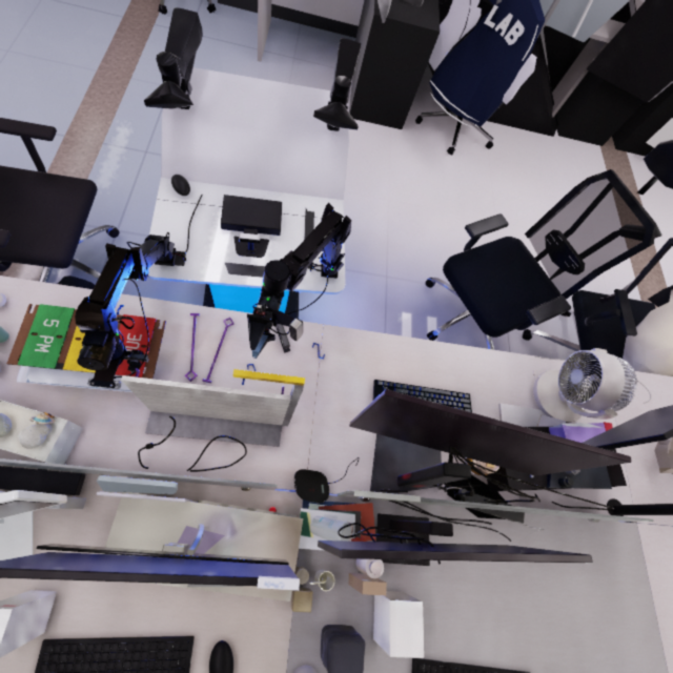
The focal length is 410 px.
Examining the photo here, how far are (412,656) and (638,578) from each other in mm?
886

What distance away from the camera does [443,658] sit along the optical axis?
3.853ft

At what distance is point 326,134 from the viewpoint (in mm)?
1725

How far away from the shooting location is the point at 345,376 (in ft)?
4.781

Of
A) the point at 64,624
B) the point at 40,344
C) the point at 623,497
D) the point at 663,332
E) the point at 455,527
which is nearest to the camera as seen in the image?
the point at 64,624

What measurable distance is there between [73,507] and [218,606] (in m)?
0.471

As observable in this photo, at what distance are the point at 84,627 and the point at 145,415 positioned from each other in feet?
1.805

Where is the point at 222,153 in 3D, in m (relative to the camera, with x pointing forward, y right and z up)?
(1.662, -0.462, 0.743)

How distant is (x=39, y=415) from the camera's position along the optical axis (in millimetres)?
1085

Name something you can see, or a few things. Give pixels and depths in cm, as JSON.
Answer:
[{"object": "brown board", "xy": [25, 325], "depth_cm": 120.3}, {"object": "green plaque", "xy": [40, 350], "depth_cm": 118.1}, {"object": "black rounded gadget", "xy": [315, 488], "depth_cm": 125.9}, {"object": "fan", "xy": [612, 385], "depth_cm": 129.3}]

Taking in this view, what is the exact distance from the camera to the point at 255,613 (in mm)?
1133

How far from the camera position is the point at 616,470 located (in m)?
1.377

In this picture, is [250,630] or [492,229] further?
[492,229]

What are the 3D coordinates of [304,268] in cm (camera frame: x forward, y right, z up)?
(106.8, -8.3, 17.6)

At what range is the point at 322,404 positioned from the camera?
1402 millimetres

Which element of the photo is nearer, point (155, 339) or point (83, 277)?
point (155, 339)

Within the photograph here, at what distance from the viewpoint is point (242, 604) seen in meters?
1.136

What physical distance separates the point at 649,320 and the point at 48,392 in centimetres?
243.7
